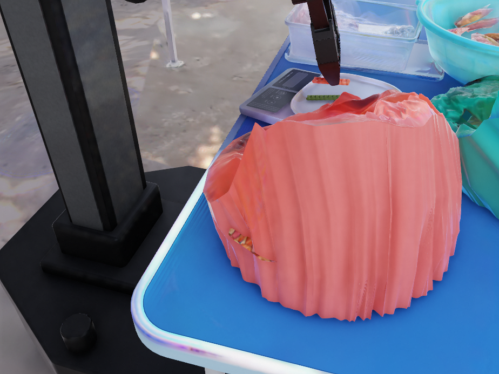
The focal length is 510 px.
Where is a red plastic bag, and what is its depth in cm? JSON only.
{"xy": [362, 172], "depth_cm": 43.3}
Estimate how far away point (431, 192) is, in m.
0.48
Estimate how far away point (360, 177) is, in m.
0.43
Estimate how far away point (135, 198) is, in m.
1.05
